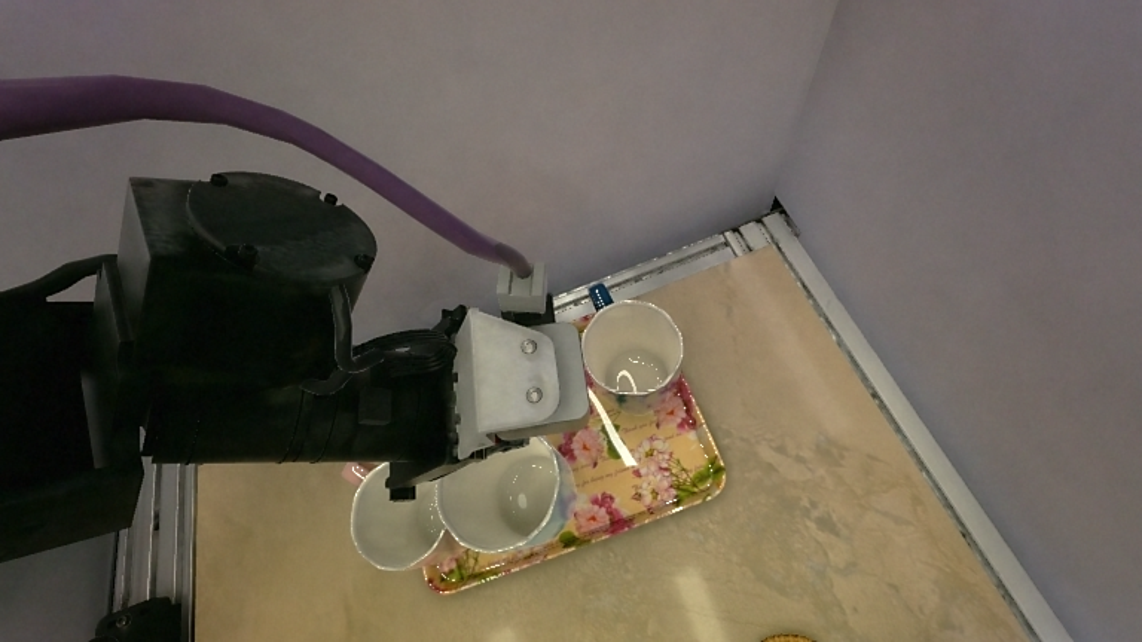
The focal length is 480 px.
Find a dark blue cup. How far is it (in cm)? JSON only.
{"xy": [622, 361], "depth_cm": 49.6}
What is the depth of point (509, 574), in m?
0.446
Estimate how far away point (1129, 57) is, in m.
0.215
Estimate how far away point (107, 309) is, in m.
0.150
